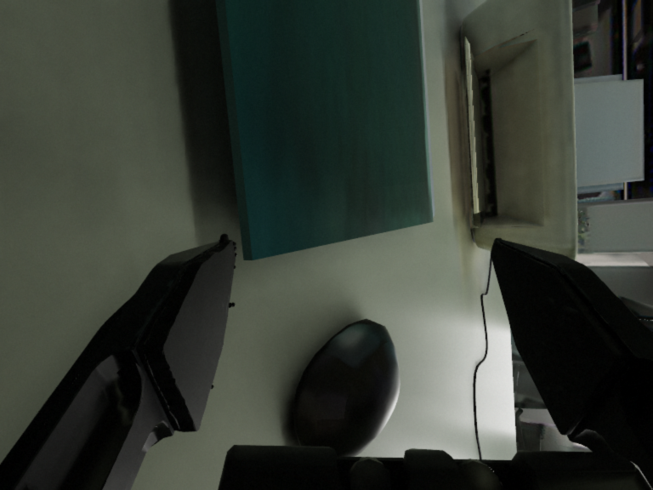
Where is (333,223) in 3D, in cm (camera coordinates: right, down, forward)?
(0.4, -1.2, 18.4)

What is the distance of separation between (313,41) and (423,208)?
0.185 m

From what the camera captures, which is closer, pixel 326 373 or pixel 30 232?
pixel 30 232

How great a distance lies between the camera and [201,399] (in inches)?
3.01

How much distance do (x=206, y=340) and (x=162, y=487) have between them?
83 mm

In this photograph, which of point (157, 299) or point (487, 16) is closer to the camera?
point (157, 299)

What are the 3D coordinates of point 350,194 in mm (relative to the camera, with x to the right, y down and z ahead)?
(14, -30, 201)

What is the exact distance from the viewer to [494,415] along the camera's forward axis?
0.791 meters

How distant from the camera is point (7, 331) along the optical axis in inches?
3.51

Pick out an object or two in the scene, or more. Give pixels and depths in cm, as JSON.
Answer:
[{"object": "dark green rectangular slab", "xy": [291, 70], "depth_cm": 15.7}, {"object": "black rounded oval block", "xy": [369, 380], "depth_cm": 18.8}]

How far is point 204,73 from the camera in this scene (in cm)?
14.3

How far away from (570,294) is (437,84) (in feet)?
1.496

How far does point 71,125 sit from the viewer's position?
10.3cm

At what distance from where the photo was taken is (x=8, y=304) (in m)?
0.089

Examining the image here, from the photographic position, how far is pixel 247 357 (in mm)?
159

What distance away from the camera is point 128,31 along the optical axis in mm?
118

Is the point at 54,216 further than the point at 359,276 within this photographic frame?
No

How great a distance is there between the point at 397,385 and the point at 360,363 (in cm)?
3.8
